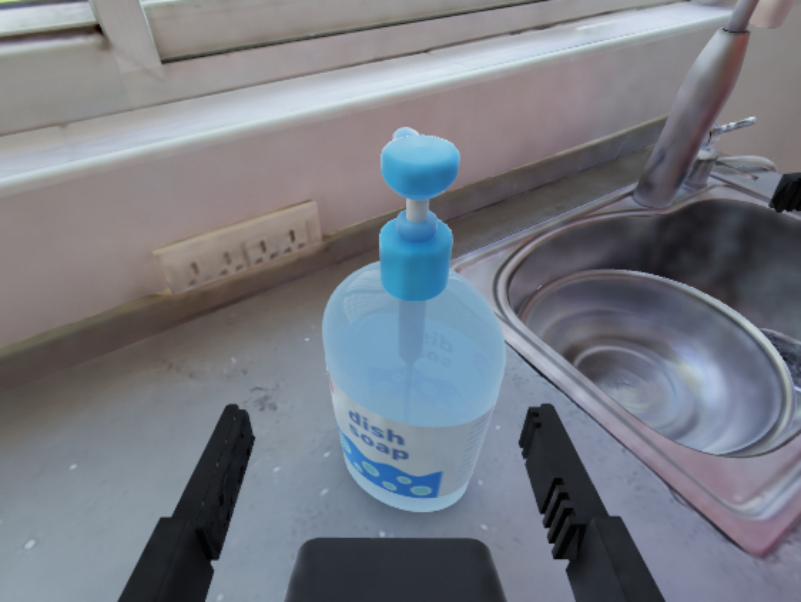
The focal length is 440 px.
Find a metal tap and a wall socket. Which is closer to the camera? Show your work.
Metal tap: pixel (690, 109), depth ≈ 56.4 cm
Wall socket: pixel (218, 263), depth ≈ 48.4 cm
Compare the depths: 48.4 < 56.4
Answer: wall socket
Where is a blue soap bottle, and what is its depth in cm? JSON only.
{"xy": [391, 313], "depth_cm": 21.7}
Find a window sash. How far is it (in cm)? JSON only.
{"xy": [224, 12], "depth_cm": 45.4}
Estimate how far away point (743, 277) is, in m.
0.72
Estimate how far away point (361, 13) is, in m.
0.53
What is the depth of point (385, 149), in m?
0.18
